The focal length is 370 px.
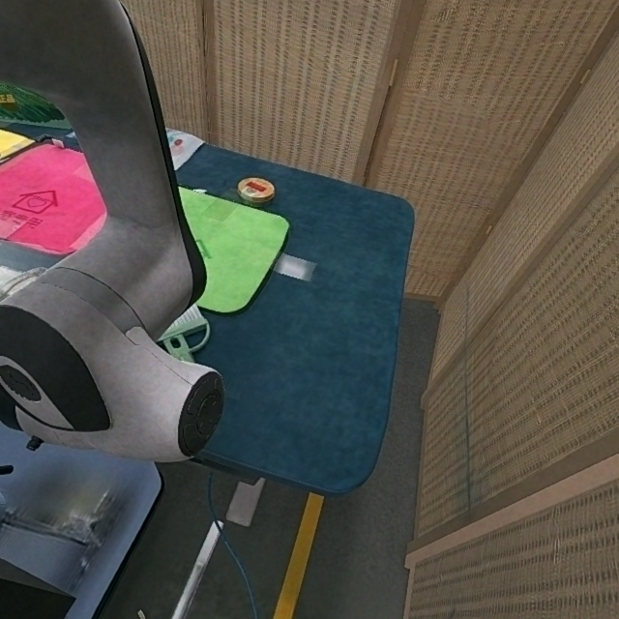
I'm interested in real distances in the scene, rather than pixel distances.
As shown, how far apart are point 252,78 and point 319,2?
0.787ft

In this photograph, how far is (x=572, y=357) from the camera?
0.61m

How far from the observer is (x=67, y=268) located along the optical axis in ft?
0.87

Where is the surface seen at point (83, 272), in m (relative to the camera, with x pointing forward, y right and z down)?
(0.264, -0.160, -0.026)

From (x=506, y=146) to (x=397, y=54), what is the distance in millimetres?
441

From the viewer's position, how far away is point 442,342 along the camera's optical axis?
1.39 m

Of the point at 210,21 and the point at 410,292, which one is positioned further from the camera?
the point at 410,292

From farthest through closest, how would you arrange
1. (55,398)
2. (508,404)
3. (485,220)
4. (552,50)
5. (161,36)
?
(485,220), (161,36), (552,50), (508,404), (55,398)

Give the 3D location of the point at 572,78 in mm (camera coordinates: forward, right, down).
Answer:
(997, 705, -619)

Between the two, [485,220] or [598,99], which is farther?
[485,220]

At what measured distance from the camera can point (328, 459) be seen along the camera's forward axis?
0.46 metres

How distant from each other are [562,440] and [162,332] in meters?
0.60

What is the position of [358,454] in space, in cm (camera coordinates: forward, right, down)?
(46.7, 6.1, 18.2)

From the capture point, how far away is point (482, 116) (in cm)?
107.2

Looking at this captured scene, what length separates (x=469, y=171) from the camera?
1.20 meters

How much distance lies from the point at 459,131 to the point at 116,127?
111.9cm

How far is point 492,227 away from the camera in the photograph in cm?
133.0

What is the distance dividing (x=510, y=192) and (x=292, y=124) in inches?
29.81

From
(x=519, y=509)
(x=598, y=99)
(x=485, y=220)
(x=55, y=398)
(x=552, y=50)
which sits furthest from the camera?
(x=485, y=220)

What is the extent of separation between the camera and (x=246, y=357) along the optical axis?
53.5cm

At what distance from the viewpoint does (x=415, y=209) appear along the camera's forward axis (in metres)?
1.30

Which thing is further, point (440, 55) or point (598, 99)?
point (440, 55)

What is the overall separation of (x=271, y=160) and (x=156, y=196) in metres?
0.98
